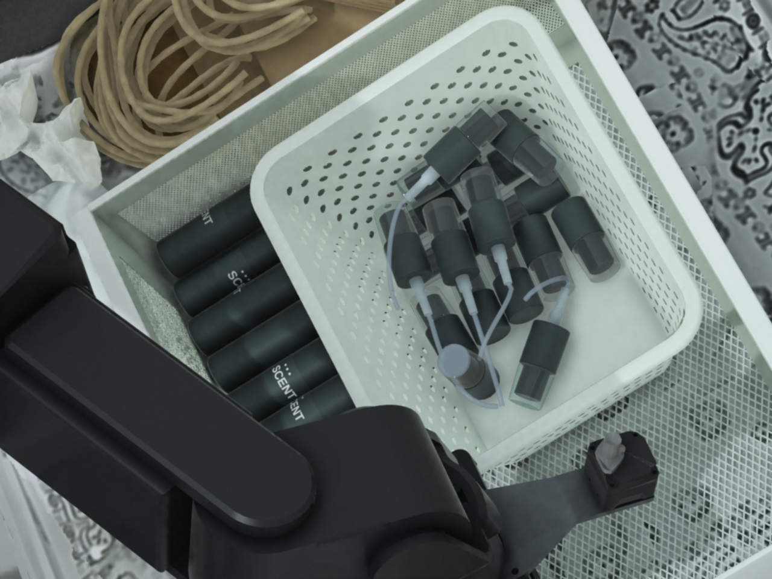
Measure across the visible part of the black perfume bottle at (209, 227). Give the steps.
Physical size ≈ 2.3 cm
Edges: (200, 213), (224, 250)
Size in the image = sqrt((224 - 200)^2 + (250 - 213)^2) = 44 px
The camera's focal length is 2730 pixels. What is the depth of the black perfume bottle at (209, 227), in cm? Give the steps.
Depth = focal length * physical size / size in the image = 2730 * 2.3 / 44 = 142.7 cm
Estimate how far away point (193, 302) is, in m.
1.444
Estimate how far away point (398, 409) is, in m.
1.162
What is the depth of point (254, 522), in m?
1.102
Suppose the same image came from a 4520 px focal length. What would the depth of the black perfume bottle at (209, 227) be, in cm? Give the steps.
Depth = focal length * physical size / size in the image = 4520 * 2.3 / 44 = 236.3 cm
